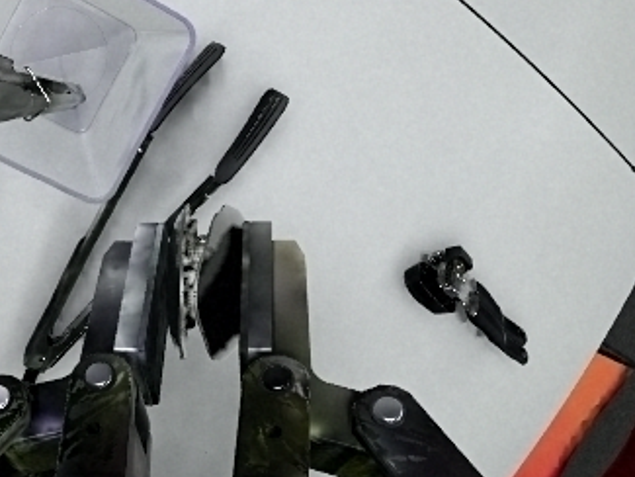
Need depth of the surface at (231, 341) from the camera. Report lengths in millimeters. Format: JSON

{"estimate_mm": 129}

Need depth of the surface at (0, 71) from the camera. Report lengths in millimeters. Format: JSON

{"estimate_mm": 284}

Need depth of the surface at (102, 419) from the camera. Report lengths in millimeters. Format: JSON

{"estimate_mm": 93}

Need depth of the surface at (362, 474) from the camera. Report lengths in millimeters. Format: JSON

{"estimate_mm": 106}

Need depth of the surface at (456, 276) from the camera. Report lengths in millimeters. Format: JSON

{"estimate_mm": 586}

